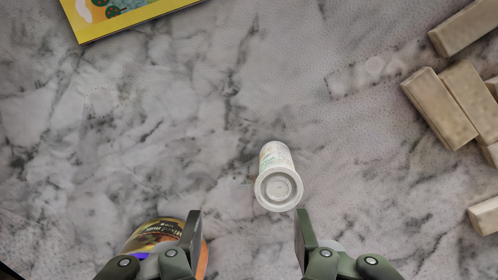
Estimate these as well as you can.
Aiming the tool tip at the wooden block at column 429, row 107 without moving forward requires 15.4 centimeters right and 4.4 centimeters up.
With the gripper as reference, point column 49, row 23 sits to the left.
Aiming the end effector at point column 436, row 98 requires, in the camera image, a move up.
For the fingers to line up with point column 449, row 97, the hand should shift 16.9 centimeters right.
For the fingers to line up with point column 436, row 98, the hand should shift 15.8 centimeters right.
Counting only the direction the gripper points, point column 436, row 98 is ahead of the jaw tips by 10.6 centimeters.
In the tool frame, the up-or-down offset from the tool line to point column 449, row 97 is 5.2 centimeters up.
Viewed through the wrist-mounted camera, point column 49, row 23 is displaced vertically from the gripper's boresight by 11.2 centimeters up.
